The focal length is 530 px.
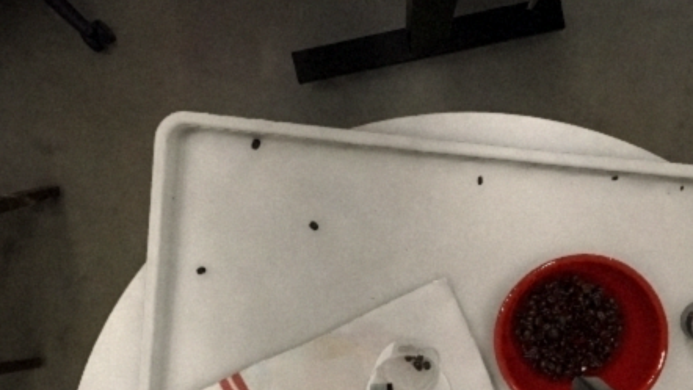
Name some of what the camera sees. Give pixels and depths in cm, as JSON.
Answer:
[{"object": "red bowl", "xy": [642, 367], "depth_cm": 49.2}, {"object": "office chair", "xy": [77, 21], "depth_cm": 127.0}]

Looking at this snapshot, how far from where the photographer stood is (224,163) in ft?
1.899

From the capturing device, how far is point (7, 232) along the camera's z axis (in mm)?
1398

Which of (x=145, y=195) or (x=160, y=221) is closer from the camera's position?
(x=160, y=221)

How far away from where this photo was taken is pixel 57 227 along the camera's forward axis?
4.538ft

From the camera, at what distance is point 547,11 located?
117.7 centimetres

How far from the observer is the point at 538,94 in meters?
1.245

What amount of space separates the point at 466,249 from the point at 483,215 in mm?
40

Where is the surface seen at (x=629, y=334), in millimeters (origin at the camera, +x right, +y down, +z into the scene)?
(290, 143, 517)

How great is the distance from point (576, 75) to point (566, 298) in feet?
2.844

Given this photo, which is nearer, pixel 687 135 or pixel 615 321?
pixel 615 321

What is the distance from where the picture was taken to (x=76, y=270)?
4.526ft

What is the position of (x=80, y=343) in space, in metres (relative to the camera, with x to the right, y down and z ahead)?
(-0.671, 0.380, 1.382)

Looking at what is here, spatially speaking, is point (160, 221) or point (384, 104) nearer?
point (160, 221)

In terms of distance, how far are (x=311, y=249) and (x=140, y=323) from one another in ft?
0.686

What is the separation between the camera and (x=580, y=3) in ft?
4.040

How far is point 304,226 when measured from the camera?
1.870ft

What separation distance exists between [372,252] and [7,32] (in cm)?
126.9
